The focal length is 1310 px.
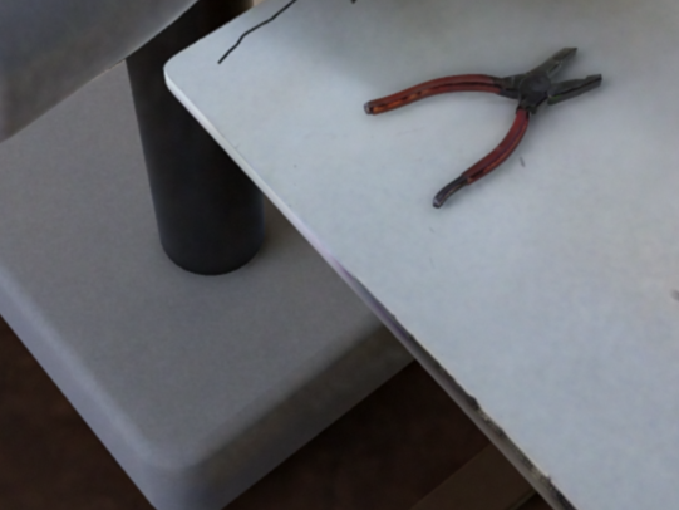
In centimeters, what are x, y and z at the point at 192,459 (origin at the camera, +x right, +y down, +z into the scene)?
(-16.4, 22.8, 146.2)

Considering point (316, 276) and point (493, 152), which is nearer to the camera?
point (493, 152)

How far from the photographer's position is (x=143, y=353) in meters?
1.519

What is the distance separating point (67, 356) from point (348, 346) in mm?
327

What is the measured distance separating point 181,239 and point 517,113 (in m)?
0.556

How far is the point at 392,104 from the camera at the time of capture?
3.510 feet

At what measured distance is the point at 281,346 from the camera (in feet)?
5.011

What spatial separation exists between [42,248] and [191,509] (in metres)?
0.364

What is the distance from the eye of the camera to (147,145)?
137.5 cm

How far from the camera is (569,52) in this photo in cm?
109.9

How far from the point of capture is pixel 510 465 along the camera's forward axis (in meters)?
1.697

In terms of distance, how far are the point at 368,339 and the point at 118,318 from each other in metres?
0.295

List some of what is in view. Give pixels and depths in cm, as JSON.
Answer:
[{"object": "red handled pliers", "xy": [529, 98], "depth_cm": 107.3}]

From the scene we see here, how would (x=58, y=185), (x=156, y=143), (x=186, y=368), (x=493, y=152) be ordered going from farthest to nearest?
(x=58, y=185) → (x=186, y=368) → (x=156, y=143) → (x=493, y=152)

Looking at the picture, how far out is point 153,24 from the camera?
68.5 cm

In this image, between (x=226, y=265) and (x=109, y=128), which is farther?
(x=109, y=128)

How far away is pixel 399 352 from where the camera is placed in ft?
5.474

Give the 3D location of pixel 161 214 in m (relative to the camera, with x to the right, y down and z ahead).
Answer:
(-0.203, -0.046, 1.491)
